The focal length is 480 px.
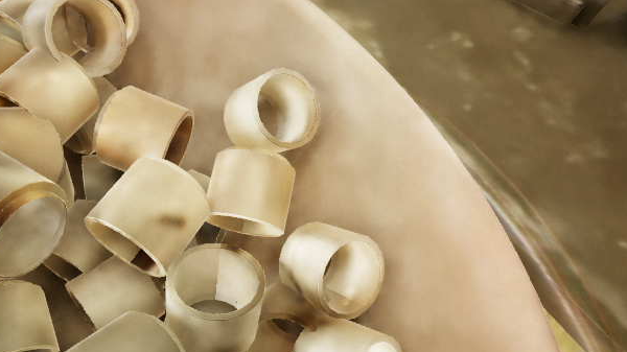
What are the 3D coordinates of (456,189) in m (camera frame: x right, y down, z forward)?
(0.041, 0.004, 0.142)

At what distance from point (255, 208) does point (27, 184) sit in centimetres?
5.8

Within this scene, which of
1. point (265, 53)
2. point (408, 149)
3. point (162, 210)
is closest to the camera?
point (162, 210)

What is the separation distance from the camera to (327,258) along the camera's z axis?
0.136m

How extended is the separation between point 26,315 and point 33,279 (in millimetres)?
33

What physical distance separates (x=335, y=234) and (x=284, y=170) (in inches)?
0.97

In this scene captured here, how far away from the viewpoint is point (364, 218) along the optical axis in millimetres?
161

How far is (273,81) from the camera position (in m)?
0.165

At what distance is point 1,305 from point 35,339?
1.4 cm

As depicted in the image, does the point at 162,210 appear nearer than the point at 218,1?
Yes

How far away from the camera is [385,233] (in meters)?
0.155

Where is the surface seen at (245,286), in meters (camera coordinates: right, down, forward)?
(-0.020, 0.032, 0.139)

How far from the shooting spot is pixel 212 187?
0.144 m

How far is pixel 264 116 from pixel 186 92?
3.7 cm

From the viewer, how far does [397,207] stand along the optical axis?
0.153 meters

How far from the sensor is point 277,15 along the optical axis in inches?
6.80

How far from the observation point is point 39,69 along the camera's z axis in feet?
0.458

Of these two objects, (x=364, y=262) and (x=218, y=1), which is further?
(x=218, y=1)

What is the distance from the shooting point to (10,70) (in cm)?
13.9

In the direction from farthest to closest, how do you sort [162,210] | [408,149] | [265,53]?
1. [265,53]
2. [408,149]
3. [162,210]

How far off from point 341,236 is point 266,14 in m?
0.086

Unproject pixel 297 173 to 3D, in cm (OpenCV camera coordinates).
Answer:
(-0.6, -0.1, 17.9)

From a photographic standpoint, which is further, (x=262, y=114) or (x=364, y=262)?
(x=262, y=114)
